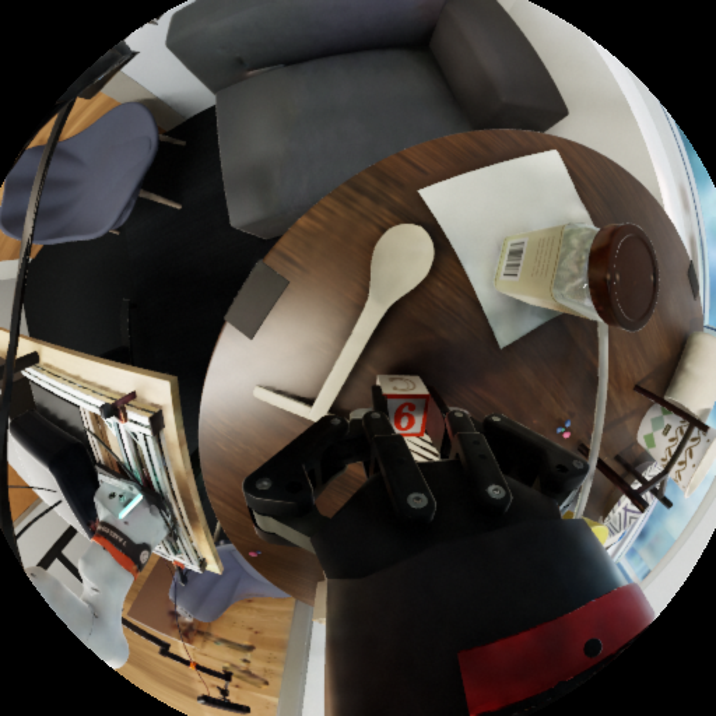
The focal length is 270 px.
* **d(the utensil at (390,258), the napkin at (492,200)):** 8.6 cm
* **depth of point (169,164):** 98.7 cm
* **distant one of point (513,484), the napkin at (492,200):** the napkin at (492,200)
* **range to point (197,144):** 96.5 cm
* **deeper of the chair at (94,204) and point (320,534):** the chair at (94,204)
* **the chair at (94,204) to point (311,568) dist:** 156.1 cm
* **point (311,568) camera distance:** 26.8 cm
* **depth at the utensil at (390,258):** 16.6 cm
